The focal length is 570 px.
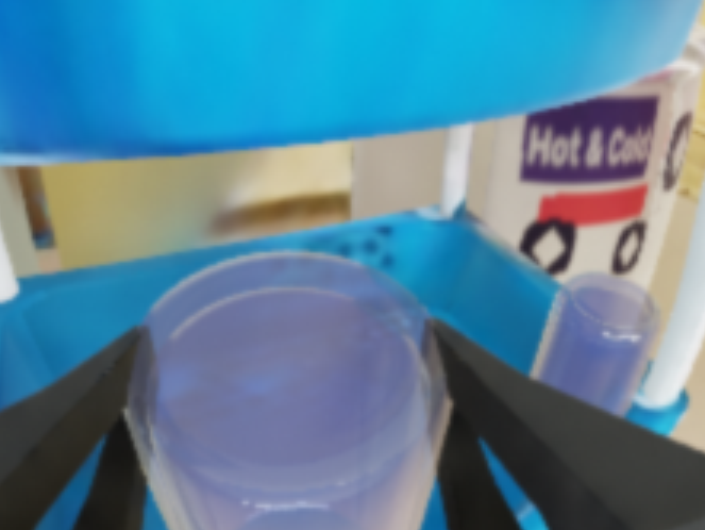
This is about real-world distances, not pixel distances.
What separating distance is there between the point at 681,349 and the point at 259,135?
0.902 feet

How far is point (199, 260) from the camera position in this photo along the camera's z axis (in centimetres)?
42.8

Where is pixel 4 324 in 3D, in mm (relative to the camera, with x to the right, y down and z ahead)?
(-238, 49, 345)

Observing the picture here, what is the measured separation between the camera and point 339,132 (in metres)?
0.126

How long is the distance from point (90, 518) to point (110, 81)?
0.082 m

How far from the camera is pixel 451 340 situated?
10.0cm

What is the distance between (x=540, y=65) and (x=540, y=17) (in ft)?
0.047

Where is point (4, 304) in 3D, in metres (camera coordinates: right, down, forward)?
(-0.248, 0.037, 0.360)

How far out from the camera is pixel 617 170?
494mm

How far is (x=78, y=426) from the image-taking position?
0.072 meters

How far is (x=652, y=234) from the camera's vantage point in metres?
0.574

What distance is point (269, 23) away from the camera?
0.099m

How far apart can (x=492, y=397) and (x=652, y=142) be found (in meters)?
0.514

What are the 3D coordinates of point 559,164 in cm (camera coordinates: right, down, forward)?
(18.6, -8.5, 48.1)

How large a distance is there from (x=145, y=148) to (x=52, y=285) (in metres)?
0.327

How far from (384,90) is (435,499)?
291 mm

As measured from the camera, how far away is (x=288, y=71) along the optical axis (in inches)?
4.23

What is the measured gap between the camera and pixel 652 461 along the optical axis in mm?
55
